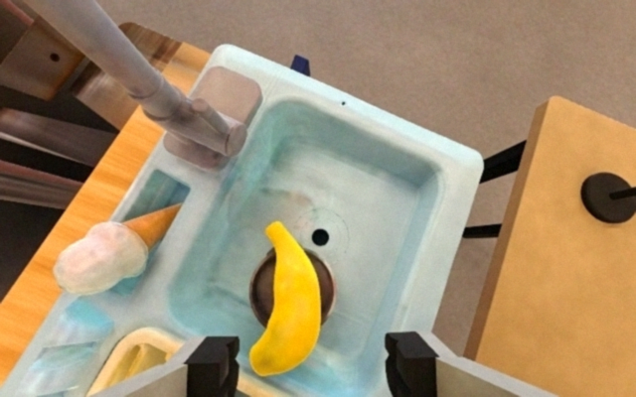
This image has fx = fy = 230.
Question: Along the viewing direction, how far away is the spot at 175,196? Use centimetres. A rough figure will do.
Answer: Depth: 23 centimetres.

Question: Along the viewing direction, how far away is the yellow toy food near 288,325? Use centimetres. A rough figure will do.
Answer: Depth: 14 centimetres.

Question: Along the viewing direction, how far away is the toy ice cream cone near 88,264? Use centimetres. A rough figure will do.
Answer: Depth: 14 centimetres.

